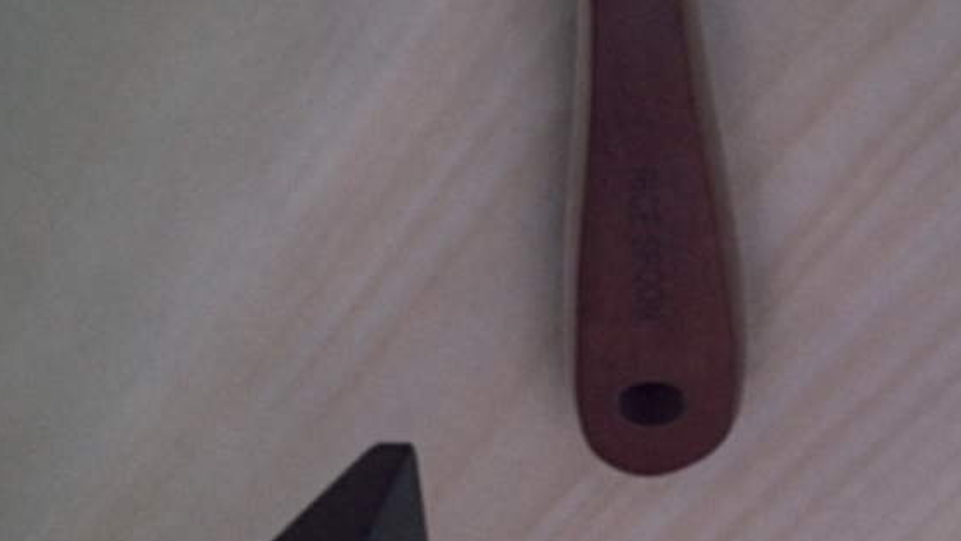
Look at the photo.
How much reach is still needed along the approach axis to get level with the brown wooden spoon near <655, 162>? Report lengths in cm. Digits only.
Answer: 6.9
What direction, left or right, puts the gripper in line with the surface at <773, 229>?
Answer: right
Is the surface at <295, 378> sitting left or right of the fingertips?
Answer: left
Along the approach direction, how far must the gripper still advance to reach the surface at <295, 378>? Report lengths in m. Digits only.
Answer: 0.083
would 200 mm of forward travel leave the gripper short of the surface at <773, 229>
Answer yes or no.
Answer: no
